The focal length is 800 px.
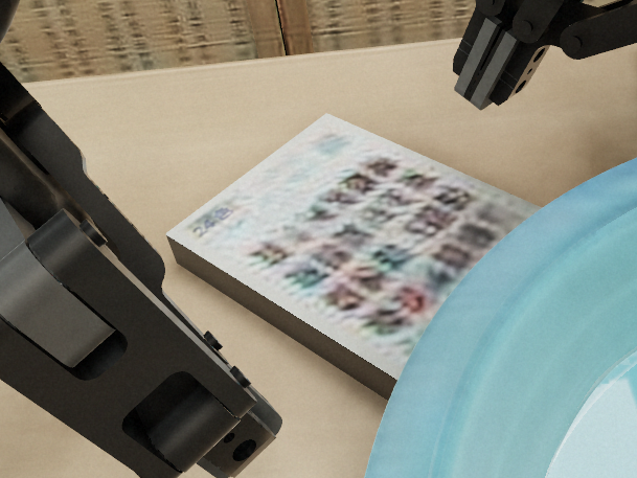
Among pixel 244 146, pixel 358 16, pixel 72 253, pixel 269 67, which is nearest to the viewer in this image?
pixel 72 253

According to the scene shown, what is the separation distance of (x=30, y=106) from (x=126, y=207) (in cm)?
21.1

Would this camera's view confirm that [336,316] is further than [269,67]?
No

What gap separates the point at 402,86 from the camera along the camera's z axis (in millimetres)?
411

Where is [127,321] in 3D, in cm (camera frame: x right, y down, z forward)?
(-3.1, 1.3, 13.2)

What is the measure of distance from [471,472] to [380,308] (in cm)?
12.3

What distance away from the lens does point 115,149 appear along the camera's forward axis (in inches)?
16.05

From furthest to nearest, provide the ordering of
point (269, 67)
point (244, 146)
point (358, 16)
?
1. point (358, 16)
2. point (269, 67)
3. point (244, 146)

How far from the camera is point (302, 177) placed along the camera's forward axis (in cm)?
34.0

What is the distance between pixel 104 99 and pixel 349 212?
0.194 m

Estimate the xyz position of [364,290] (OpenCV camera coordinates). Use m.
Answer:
(0.017, 0.018, 0.287)

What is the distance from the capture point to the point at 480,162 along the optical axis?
356 mm

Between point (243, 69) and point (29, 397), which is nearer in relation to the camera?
point (29, 397)

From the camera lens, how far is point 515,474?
178 mm

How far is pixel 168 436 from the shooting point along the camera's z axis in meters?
0.153

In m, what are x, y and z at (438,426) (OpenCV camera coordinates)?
(0.023, 0.036, 0.155)

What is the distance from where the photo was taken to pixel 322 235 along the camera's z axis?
0.312 m

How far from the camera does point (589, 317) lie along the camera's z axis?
0.647 ft

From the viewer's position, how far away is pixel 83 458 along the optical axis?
10.82 inches

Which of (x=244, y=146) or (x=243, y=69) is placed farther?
(x=243, y=69)

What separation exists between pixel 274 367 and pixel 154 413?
134 millimetres

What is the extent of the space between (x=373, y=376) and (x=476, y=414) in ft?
0.348

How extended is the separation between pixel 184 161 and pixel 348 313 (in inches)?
5.85
